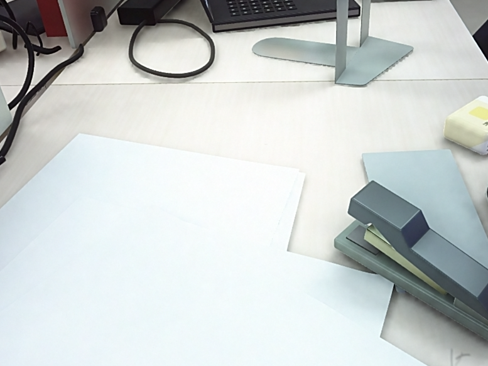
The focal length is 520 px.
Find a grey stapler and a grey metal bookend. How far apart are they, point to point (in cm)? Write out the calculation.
Grey stapler: at (444, 270), depth ≈ 35.0 cm
Grey metal bookend: at (371, 54), depth ≈ 72.0 cm
Offset across the image ≈ 21.5 cm
Depth offset = 72.0 − 35.0 = 37.0 cm
Straight-line distance = √(offset across the image² + depth offset²) = √(21.5² + 37.0²) = 42.8 cm
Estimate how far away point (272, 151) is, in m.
0.547
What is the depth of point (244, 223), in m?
0.452
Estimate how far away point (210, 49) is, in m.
0.770
